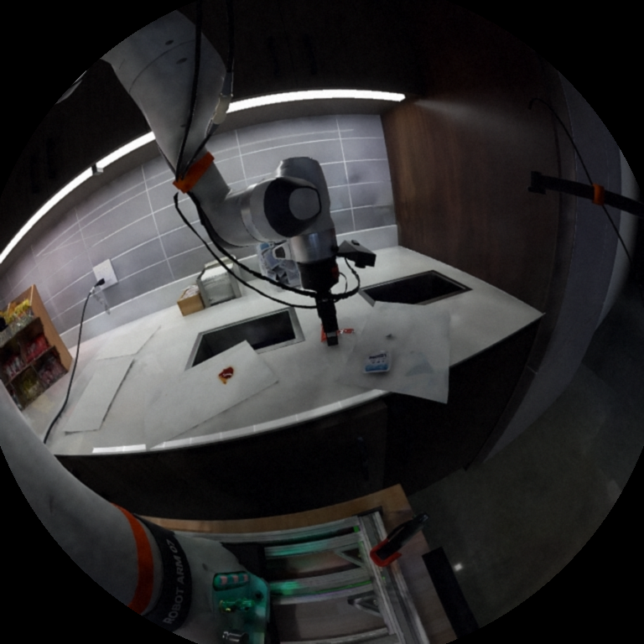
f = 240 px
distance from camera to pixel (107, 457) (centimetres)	29.5
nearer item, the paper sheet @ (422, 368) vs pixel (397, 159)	paper sheet @ (422, 368)
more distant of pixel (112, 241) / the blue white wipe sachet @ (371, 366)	pixel (112, 241)
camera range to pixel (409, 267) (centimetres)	77.5
